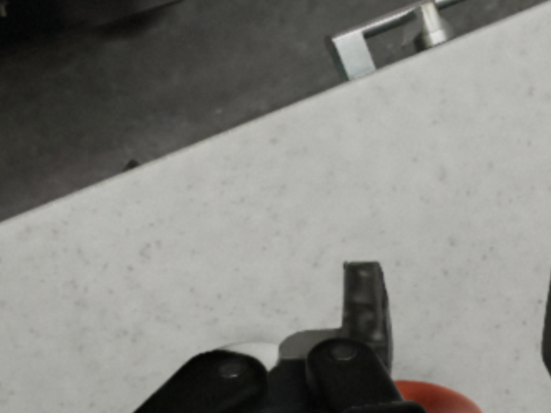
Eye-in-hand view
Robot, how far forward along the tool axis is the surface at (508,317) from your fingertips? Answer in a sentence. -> In the pointing direction, the distance still to close between the jaws and the surface at (508,317) is 158 mm.
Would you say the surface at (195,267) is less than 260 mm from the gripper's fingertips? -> Yes.
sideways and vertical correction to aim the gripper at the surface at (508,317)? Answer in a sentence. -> Before approaching the surface at (508,317), the arm must first move 52 mm to the right and 85 mm down.
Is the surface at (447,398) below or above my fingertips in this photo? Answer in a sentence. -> In the photo, the surface at (447,398) is below the fingertips.
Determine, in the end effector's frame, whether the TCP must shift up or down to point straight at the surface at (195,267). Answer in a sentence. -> In the gripper's own frame, pointing straight at the surface at (195,267) requires the gripper to move down.
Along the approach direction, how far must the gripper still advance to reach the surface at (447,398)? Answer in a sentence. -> The approach depth from the fingertips to the surface at (447,398) is about 93 mm.
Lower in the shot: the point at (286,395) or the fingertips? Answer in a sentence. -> In the shot, the point at (286,395) appears lower than the fingertips.
